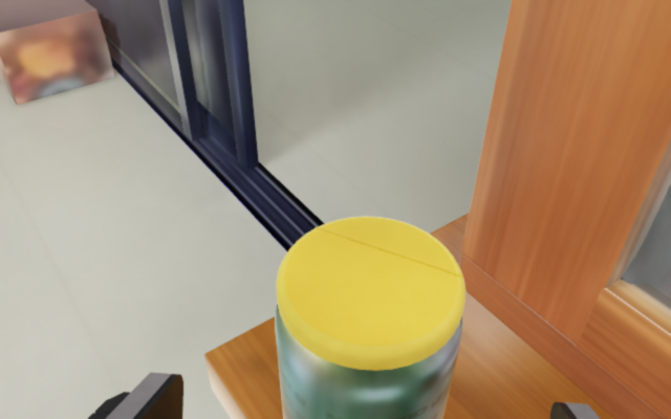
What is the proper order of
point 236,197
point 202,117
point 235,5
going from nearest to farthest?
point 235,5 < point 236,197 < point 202,117

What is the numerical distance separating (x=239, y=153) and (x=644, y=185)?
5.335 feet

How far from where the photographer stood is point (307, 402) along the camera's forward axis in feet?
0.691

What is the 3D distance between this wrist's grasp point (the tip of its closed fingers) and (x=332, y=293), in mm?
58

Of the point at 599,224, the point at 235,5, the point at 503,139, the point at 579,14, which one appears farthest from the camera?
the point at 235,5

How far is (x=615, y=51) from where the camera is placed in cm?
22.0

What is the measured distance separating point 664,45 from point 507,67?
0.070 metres

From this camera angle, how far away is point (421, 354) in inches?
7.42

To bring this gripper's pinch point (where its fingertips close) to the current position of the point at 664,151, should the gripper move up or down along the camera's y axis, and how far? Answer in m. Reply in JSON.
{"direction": "up", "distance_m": 0.071}

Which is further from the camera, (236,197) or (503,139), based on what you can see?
(236,197)

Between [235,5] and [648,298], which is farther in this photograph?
[235,5]

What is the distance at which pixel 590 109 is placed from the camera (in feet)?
0.782

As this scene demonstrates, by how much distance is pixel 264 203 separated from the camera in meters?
1.696

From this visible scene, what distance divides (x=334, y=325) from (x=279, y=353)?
0.117 ft

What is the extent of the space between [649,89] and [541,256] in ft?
0.332

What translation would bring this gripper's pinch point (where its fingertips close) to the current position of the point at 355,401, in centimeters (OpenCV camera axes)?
(0.0, 1.2, 5.0)

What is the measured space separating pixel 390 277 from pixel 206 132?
182.8cm

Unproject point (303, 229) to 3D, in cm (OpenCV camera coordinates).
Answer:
(-8.5, 5.4, 161.6)

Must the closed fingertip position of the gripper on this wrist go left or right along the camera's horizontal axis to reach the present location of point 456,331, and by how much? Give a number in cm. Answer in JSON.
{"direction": "right", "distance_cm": 3.4}

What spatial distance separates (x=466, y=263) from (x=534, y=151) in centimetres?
9.7

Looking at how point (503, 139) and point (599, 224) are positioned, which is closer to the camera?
point (599, 224)

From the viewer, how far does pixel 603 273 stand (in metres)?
0.265

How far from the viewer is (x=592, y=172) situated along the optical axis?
9.80 inches

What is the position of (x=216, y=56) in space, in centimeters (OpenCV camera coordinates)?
(-33.1, -42.7, 169.8)

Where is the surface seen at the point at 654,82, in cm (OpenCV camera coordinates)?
(11.1, -4.4, 21.3)

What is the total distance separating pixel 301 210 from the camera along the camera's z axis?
5.501 feet

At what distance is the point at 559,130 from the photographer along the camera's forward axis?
0.836 feet
